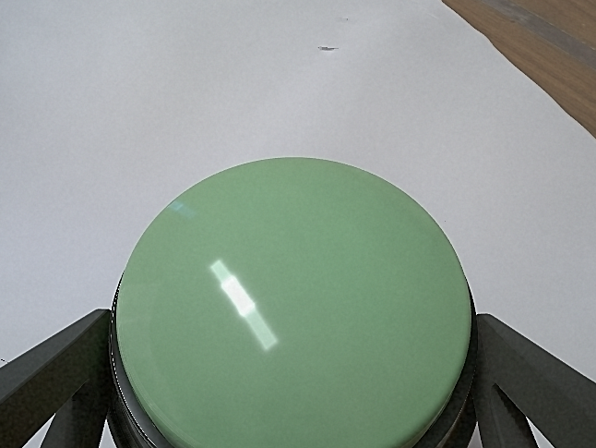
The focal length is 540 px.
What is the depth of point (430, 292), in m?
0.10
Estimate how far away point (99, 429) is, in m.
0.11
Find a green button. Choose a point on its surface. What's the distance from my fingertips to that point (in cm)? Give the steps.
Where the fingertips would meet: pixel (295, 333), depth ≈ 11.7 cm
Green button: pixel (245, 394), depth ≈ 9.0 cm
Forward = object depth - fingertip depth = 9.0 - 11.7 = -2.7 cm
Right of the fingertips ≈ -0.7 cm
Down from the fingertips ≈ 0.4 cm
Total distance = √(forward² + right² + down²) = √((-2.7)² + (-0.7)² + 0.4²) = 2.8 cm
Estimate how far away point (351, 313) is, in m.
0.10
